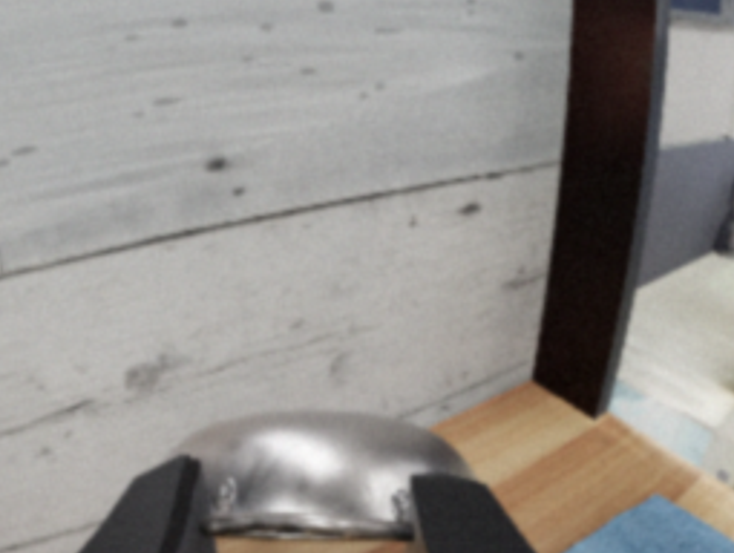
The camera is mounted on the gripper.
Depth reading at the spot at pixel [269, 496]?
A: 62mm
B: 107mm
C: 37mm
B: 107mm
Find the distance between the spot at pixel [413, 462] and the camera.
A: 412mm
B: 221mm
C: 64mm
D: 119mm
D: 119mm
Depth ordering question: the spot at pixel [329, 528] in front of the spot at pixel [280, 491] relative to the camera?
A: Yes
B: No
A: Yes
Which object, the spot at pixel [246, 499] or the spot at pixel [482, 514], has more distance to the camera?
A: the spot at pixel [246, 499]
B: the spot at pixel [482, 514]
A: the spot at pixel [246, 499]
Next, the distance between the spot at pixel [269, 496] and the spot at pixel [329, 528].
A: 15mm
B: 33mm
B: 33mm
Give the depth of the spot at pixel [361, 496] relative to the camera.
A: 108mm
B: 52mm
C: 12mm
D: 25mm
A: 108mm
